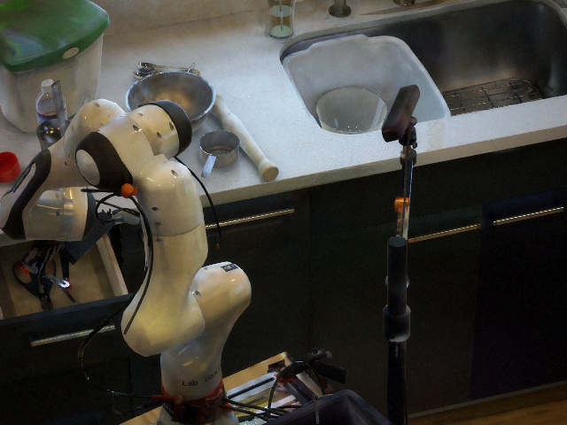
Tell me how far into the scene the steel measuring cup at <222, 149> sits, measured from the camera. Maybe 4.40 meters.
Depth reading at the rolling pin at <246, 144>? I'd estimate 4.37 meters.
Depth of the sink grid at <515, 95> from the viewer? About 4.93 meters.
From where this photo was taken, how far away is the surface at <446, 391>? Approximately 4.92 meters.
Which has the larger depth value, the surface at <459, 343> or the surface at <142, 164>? It's the surface at <459, 343>.
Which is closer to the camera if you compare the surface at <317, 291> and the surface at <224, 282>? The surface at <224, 282> sits closer.
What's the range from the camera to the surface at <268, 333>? Somewhere near 4.62 meters.
